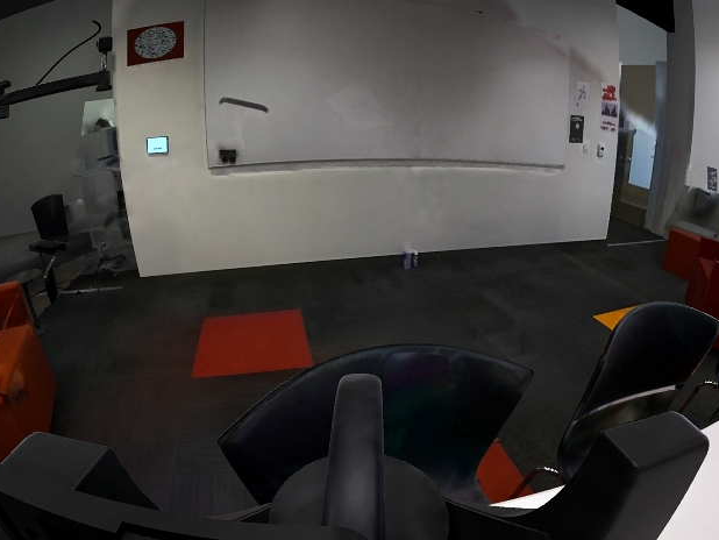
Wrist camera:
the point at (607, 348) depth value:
2 feet.
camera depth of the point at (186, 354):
6 feet.
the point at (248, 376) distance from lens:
6 feet.
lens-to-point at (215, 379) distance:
6 feet.
